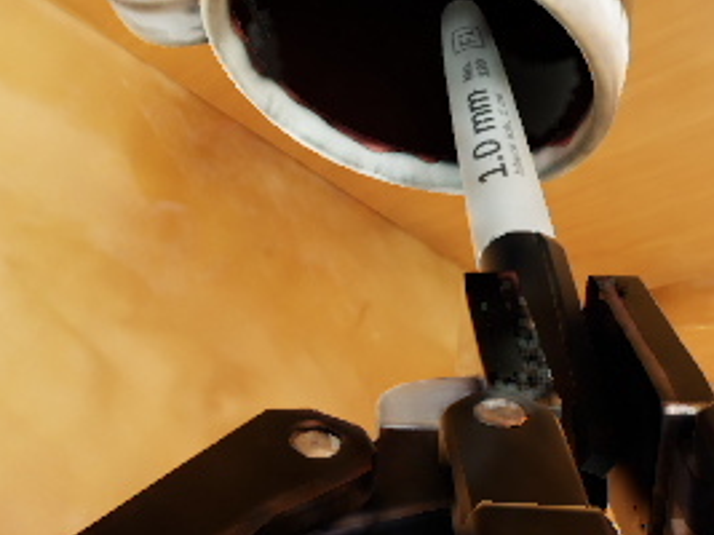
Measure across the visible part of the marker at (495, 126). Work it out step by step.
Physical size ~ 1.1 cm
Edges: (454, 135), (520, 122)
Size in pixels = sqrt((520 - 454)**2 + (135 - 122)**2) = 67 px
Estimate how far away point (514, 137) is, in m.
0.208
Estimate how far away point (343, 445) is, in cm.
11.8
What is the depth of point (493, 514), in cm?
10.0
